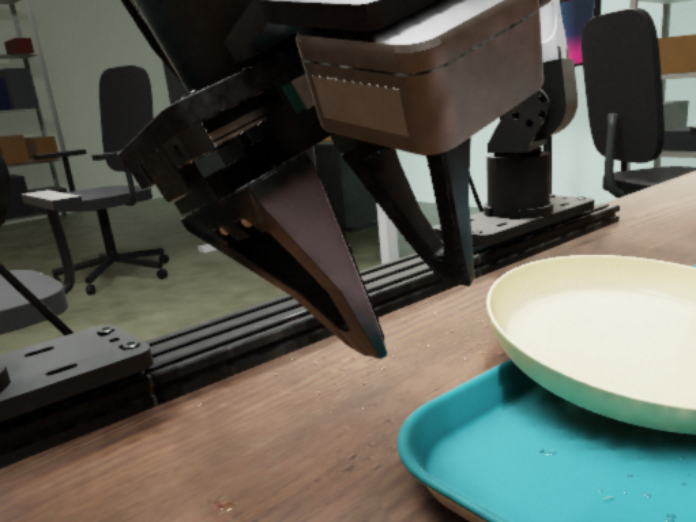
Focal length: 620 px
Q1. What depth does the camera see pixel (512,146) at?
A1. Seen from the camera, pixel (512,146) lies at a depth of 571mm.

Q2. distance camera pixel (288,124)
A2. From where the picture was taken, pixel (288,124) is about 174mm away.

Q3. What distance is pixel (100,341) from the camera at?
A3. From the look of it, pixel (100,341) is 378mm from the camera.

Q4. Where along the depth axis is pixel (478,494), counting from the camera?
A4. Pixel (478,494) has a depth from the camera of 250mm.

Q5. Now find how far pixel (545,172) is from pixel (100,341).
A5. Pixel (100,341) and pixel (545,172) are 420mm apart.

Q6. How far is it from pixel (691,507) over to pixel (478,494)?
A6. From pixel (691,507) to pixel (478,494) it is 83mm.

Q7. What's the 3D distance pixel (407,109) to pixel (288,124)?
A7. A straight line from pixel (407,109) to pixel (288,124) would be 57mm long.

